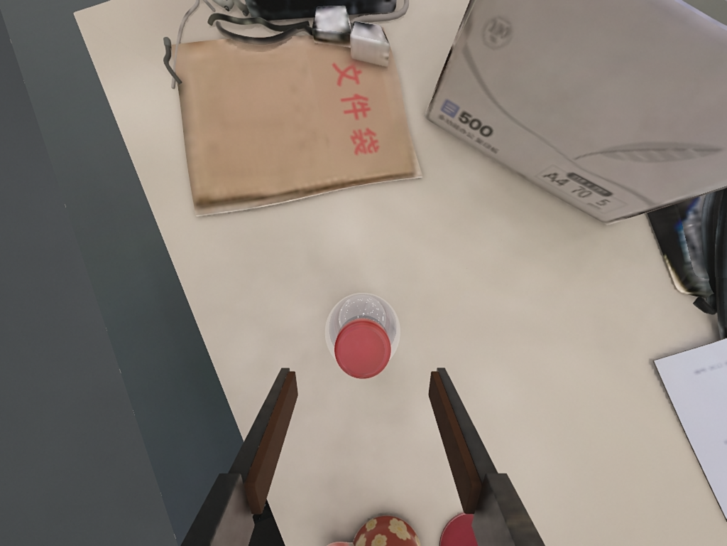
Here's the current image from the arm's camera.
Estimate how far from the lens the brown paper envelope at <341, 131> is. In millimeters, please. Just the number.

383

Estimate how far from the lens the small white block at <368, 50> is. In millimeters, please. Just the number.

372

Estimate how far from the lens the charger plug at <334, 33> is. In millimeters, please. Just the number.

377

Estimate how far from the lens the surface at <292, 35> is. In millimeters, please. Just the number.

396

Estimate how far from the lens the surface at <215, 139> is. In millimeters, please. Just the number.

382

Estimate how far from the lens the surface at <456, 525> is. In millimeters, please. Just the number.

332

